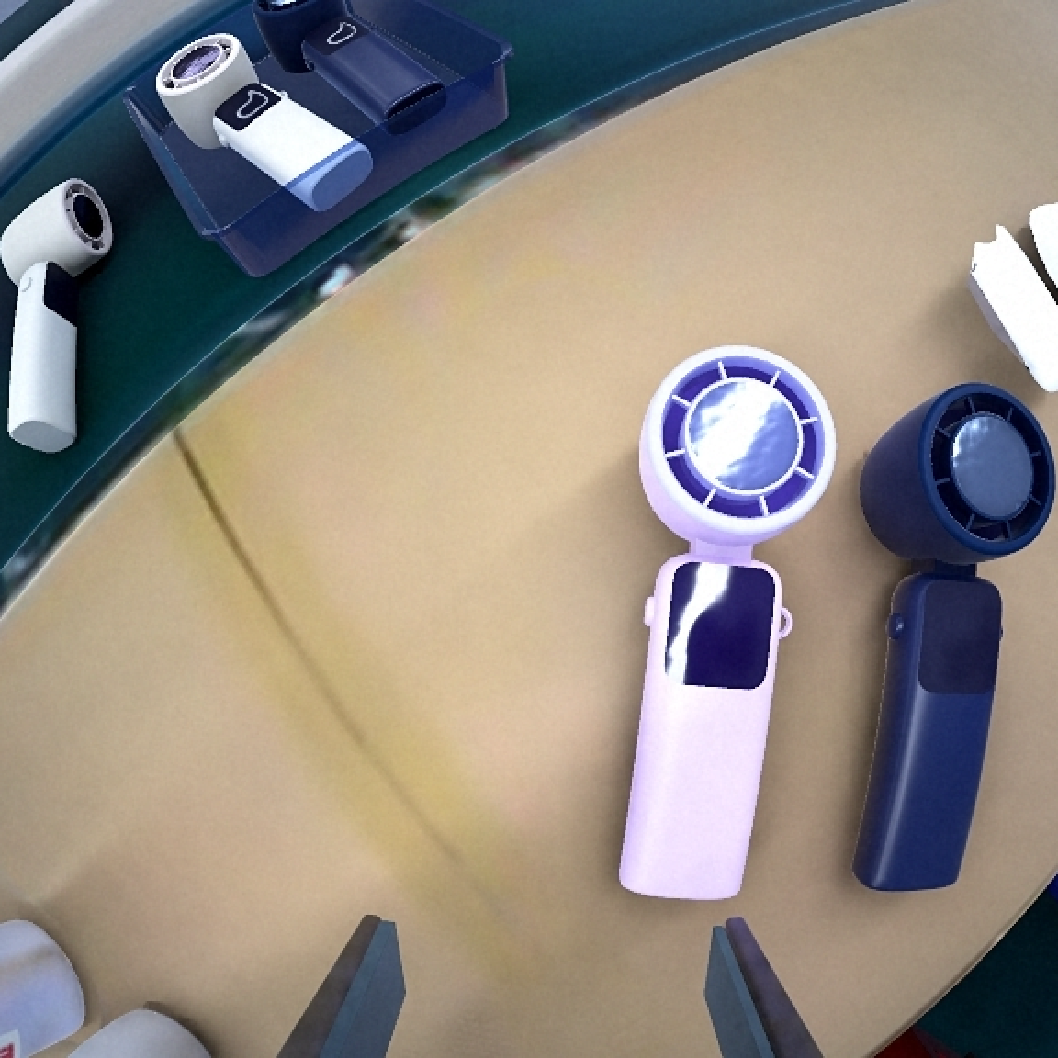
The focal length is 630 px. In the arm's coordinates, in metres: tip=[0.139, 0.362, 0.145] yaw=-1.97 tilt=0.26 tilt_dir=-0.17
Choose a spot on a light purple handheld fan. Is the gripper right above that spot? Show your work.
Light purple handheld fan: pixel (715, 414)
Where the gripper would land: (571, 860)
Error right in the picture ≈ 0.042 m
Error up in the picture ≈ 0.130 m
Picture right, in the arm's axes = (cos(yaw), sin(yaw)) = (cos(-1.97), sin(-1.97)) = (-0.389, -0.921)
Picture up, in the arm's axes = (-sin(yaw), cos(yaw)) = (0.921, -0.389)
Move = error right × picture right + error up × picture up = 0.042 × (-0.389, -0.921) + 0.130 × (0.921, -0.389) = (0.103, -0.089) m
Goal = tip + move = (0.139, 0.362) + (0.103, -0.089) = (0.242, 0.273) m
Distance to move = √(0.103² + (-0.089)²) = 0.136 m
Lined up (within 0.02 m)? 0.136 ≥ 0.02, so no
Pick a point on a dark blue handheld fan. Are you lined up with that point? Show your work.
Dark blue handheld fan: pixel (976, 450)
Where the gripper would land: (571, 860)
Error right in the picture ≈ 0.121 m
Error up in the picture ≈ 0.122 m
Picture right, in the arm's axes = (cos(yaw), sin(yaw)) = (cos(-1.97), sin(-1.97)) = (-0.389, -0.921)
Picture up, in the arm's axes = (-sin(yaw), cos(yaw)) = (0.921, -0.389)
Move = error right × picture right + error up × picture up = 0.121 × (-0.389, -0.921) + 0.122 × (0.921, -0.389) = (0.065, -0.159) m
Goal = tip + move = (0.139, 0.362) + (0.065, -0.159) = (0.204, 0.203) m
Distance to move = √(0.065² + (-0.159)²) = 0.172 m
Lined up (within 0.02 m)? 0.172 ≥ 0.02, so no
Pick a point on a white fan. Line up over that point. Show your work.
White fan: pixel (41, 248)
Where the gripper would land: (571, 860)
Error right in the picture ≈ -0.285 m
Error up in the picture ≈ 0.265 m
Picture right, in the arm's axes = (cos(yaw), sin(yaw)) = (cos(-1.97), sin(-1.97)) = (-0.389, -0.921)
Picture up, in the arm's axes = (-sin(yaw), cos(yaw)) = (0.921, -0.389)
Move = error right × picture right + error up × picture up = -0.285 × (-0.389, -0.921) + 0.265 × (0.921, -0.389) = (0.355, 0.159) m
Goal = tip + move = (0.139, 0.362) + (0.355, 0.159) = (0.494, 0.521) m
Distance to move = √(0.355² + 0.159²) = 0.389 m
Already lined up (within 0.02 m)? 0.389 ≥ 0.02, so no
